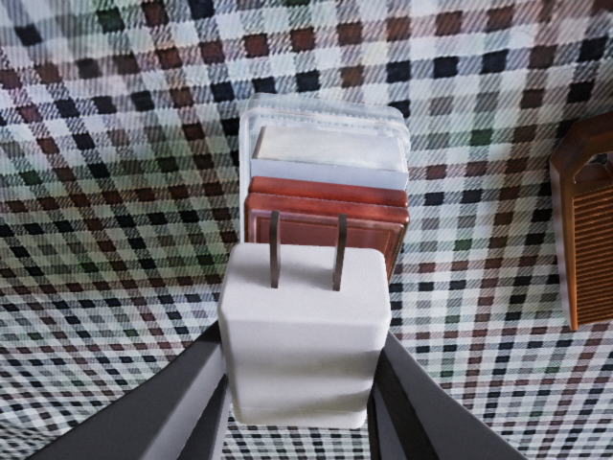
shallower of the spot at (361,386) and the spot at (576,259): the spot at (361,386)
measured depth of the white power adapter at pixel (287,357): 0.094 metres
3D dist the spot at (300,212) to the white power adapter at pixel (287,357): 0.035 metres
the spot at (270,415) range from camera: 0.113 metres
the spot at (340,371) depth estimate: 0.097 metres
